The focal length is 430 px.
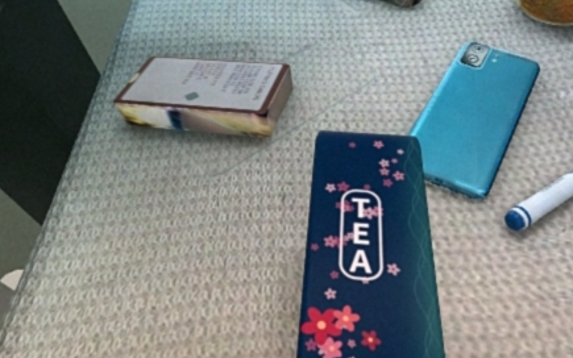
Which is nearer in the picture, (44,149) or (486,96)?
(486,96)

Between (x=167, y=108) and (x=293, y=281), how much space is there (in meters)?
0.163

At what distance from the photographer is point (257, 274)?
0.858 ft

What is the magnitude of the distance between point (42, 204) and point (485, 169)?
25.25 inches

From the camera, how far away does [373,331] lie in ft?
0.490

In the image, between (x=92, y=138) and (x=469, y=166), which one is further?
(x=92, y=138)

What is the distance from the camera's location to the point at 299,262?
263 mm

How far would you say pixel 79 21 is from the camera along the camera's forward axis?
1.824 m

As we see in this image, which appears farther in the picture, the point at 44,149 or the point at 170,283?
the point at 44,149

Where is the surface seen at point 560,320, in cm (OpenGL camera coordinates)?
(15.4, -7.9, -21.5)

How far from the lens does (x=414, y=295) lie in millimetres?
156

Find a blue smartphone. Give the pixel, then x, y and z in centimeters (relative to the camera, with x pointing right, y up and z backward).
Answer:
(459,134), at (12.7, 3.2, -30.3)

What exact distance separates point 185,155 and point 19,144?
1.194ft

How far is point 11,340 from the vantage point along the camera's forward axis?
0.843 feet

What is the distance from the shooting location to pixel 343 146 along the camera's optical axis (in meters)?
0.211

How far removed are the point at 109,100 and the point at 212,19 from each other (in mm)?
133

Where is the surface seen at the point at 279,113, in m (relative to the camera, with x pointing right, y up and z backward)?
(-0.002, 0.049, -0.346)

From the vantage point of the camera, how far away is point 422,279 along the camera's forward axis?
16.0 centimetres
